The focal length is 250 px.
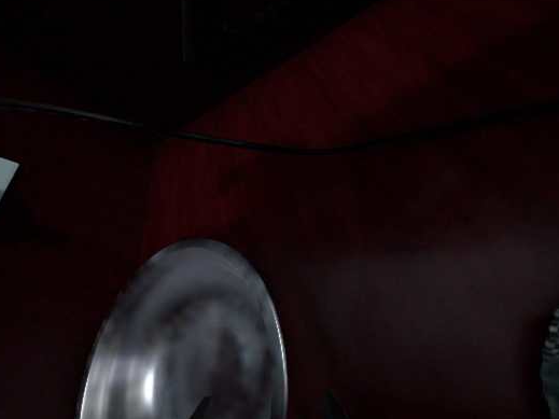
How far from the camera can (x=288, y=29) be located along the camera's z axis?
0.226 feet

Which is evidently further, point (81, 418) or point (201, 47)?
point (81, 418)

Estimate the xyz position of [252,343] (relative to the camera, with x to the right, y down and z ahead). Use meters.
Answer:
(-0.019, 0.097, 0.183)

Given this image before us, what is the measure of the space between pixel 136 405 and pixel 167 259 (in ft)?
0.38

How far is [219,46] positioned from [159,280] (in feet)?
0.63

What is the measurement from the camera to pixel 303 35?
0.232 feet

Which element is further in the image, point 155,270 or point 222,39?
point 155,270

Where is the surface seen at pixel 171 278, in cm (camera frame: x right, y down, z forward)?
(-9.0, 5.8, 21.3)

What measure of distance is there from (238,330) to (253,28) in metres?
0.19

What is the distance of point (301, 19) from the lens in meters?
0.07

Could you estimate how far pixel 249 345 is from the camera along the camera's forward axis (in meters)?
0.18

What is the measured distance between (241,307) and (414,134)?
18.1cm

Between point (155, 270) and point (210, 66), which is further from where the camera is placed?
point (155, 270)

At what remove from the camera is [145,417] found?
7.60 inches

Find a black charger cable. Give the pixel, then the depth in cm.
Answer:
(120, 123), 13.9 cm

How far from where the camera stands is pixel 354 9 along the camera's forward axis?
2.52 inches

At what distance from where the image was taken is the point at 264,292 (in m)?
0.14

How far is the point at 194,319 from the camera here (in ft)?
0.72
